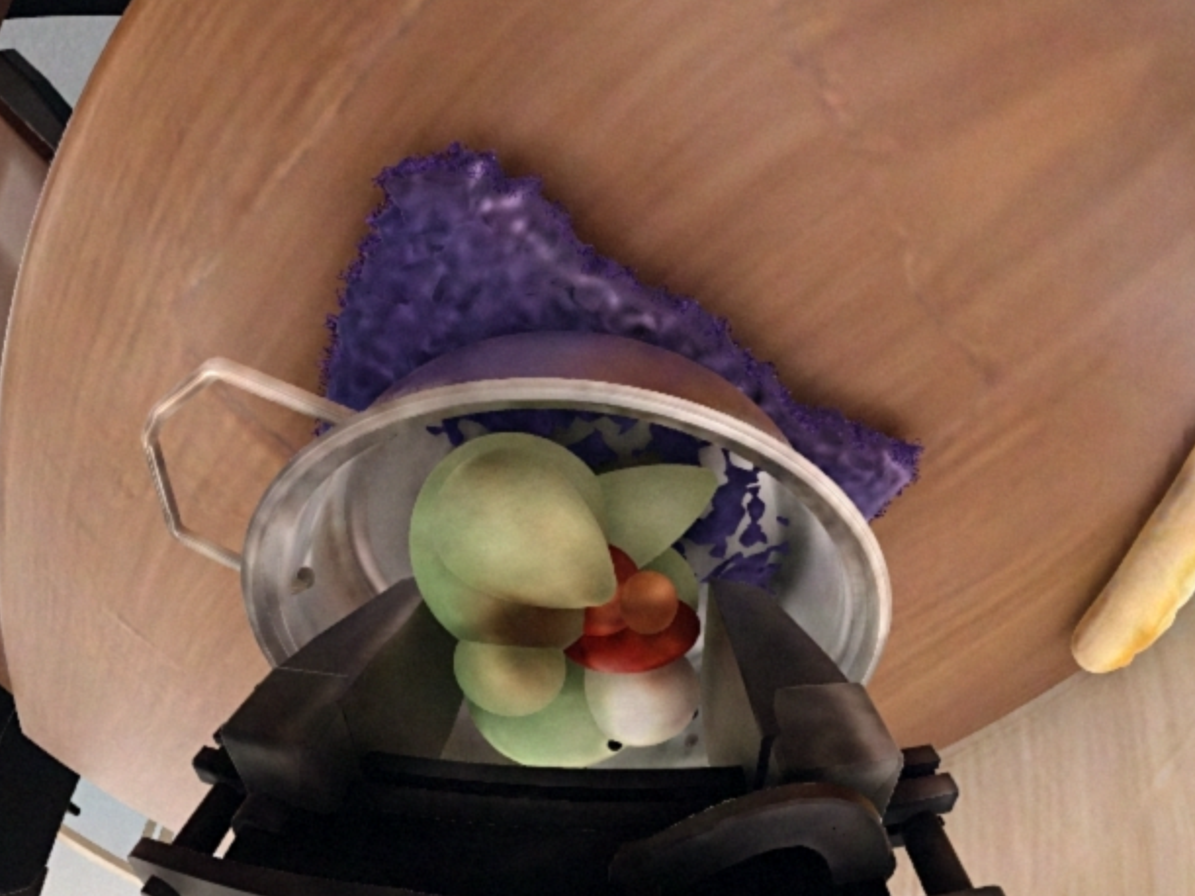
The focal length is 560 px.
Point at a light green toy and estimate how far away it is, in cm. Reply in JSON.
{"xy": [486, 523], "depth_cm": 6.0}
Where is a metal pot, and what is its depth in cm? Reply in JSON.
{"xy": [351, 509], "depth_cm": 9.8}
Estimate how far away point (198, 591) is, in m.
0.131
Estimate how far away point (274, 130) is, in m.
0.066
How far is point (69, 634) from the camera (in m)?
0.151
